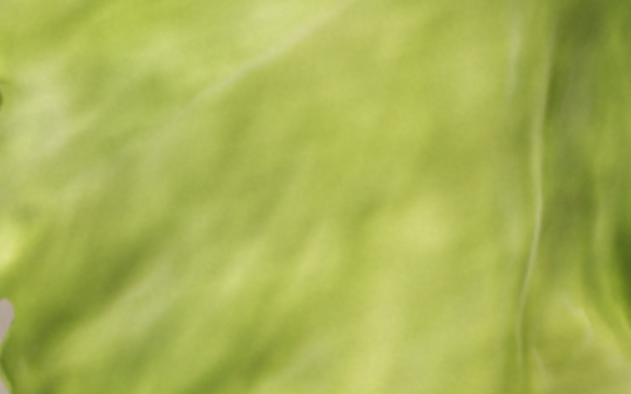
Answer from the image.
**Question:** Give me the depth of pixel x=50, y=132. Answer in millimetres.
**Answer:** Approx. 105 mm

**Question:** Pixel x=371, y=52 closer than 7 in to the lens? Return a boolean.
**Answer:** True

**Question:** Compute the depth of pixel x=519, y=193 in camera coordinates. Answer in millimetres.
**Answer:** Approx. 100 mm

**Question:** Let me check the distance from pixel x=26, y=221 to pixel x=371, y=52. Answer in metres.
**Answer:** Approx. 0.031 m

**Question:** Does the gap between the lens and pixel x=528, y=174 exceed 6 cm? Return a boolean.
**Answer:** True

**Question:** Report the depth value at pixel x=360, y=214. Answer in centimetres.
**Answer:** Approx. 10.2 cm

